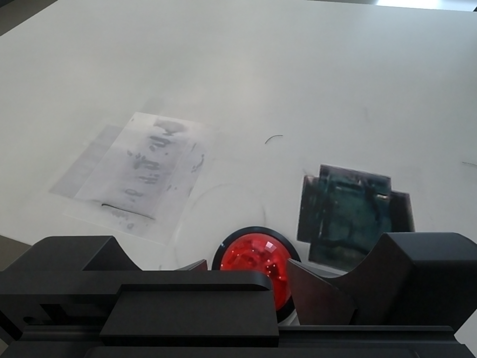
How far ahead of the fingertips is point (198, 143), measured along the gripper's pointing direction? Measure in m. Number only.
0.243
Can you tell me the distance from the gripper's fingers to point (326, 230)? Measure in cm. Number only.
16.8
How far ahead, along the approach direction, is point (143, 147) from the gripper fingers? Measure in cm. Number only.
23.8
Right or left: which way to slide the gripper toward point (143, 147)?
left
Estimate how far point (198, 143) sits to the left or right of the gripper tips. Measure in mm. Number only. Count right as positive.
-82
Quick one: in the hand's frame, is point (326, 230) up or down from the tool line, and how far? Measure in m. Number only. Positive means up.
-0.064
